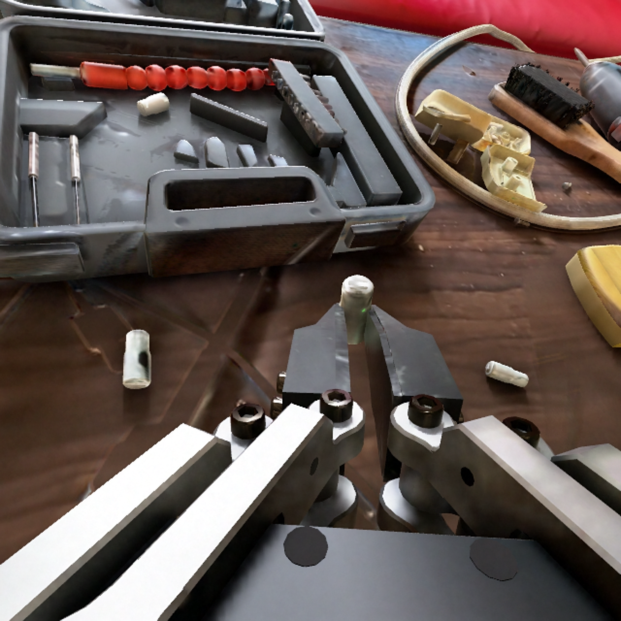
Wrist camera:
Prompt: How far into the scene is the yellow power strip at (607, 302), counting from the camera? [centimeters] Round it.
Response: 24 centimeters or so.

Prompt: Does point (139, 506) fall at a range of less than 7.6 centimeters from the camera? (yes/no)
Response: Yes

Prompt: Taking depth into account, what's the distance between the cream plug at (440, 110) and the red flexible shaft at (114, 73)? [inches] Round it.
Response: I get 8 inches.

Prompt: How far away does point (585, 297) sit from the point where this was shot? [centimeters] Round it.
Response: I'd say 25 centimeters.

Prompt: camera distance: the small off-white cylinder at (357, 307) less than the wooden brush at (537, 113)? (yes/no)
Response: Yes

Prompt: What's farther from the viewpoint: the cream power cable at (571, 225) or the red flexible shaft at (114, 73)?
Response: The cream power cable is further away.

